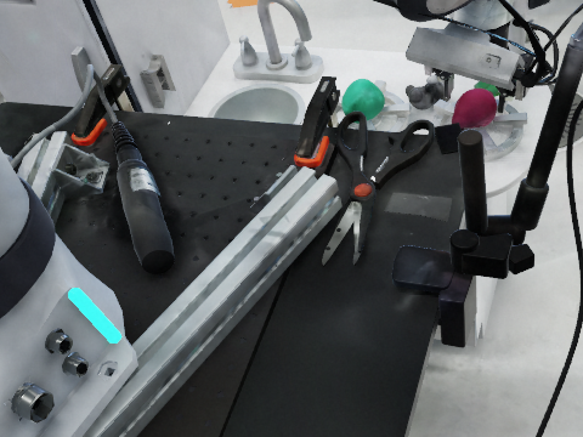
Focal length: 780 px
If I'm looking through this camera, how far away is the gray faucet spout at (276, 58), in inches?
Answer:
~51.5 inches
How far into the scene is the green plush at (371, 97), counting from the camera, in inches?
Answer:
~44.8 inches
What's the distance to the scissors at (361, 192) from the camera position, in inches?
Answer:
~28.8 inches
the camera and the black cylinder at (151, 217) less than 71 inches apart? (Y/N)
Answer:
Y
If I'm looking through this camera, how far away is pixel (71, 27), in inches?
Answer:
~42.2 inches
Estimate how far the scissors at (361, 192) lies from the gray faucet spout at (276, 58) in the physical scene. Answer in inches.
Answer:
~24.9 inches
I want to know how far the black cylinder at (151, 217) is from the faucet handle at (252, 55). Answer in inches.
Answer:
~26.1 inches
